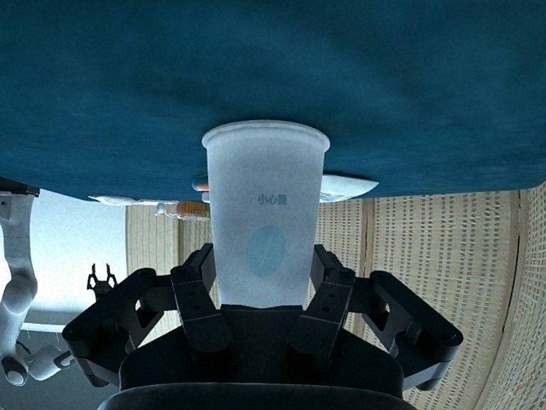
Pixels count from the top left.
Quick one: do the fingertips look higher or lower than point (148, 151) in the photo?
The fingertips are lower in the photo.
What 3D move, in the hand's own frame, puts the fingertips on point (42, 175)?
Estimate: 32 centimetres left, 6 centimetres up and 10 centimetres forward.
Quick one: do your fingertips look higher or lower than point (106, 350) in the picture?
The fingertips are higher in the picture.
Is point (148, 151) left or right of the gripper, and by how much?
9 centimetres left.
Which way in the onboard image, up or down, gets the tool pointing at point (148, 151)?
In the picture, up.
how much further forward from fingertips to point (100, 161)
Approx. 4 centimetres.
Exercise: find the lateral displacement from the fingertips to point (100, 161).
Probably 15 centimetres left.
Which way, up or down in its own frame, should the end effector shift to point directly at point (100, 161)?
To aim directly at point (100, 161), the end effector must shift, in its own frame, up.
